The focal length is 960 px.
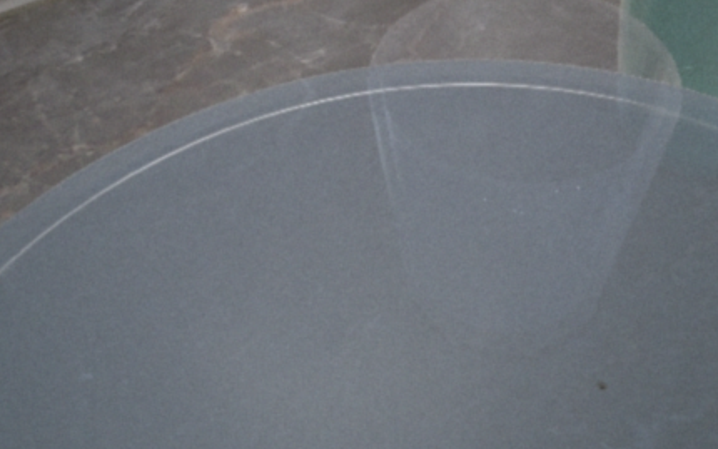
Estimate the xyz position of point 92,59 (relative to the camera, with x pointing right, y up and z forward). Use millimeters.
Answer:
(-112, 69, 415)

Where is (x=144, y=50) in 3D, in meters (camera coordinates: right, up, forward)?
(-0.090, 0.073, 0.417)

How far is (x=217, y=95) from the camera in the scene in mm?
396

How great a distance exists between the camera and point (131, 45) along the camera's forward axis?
0.420 meters

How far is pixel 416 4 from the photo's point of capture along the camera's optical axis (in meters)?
0.429

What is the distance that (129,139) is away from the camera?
38.2 centimetres

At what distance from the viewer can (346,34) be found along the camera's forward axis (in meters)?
0.418

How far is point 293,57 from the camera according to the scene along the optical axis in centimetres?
41.0

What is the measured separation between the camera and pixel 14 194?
36.6 centimetres

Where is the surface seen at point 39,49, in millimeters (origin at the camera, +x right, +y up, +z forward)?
(-135, 74, 421)

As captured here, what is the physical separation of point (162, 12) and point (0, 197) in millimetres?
117

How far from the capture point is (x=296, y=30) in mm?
421

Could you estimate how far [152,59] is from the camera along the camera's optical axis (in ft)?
1.356
